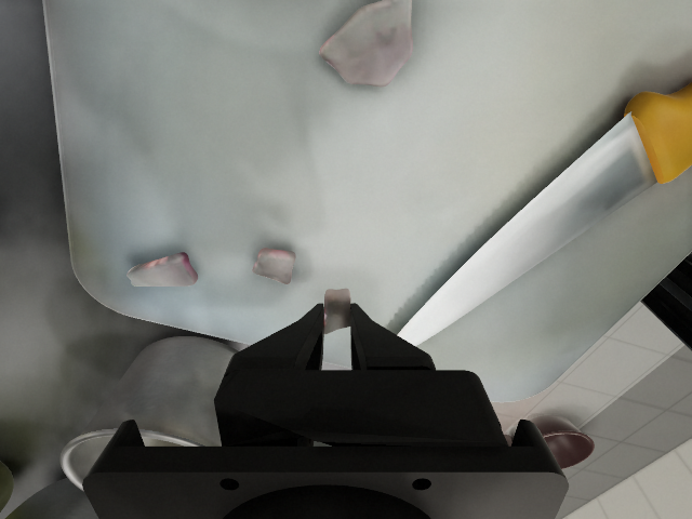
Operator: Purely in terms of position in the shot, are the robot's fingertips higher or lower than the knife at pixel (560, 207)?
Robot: The robot's fingertips are lower in the shot.
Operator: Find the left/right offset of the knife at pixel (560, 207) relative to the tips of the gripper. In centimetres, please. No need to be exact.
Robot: About 11 cm to the right.
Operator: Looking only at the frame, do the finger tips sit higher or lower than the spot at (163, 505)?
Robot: The finger tips are higher in the frame.
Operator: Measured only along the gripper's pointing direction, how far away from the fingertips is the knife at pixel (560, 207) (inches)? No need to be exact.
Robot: 1 in along the approach axis.
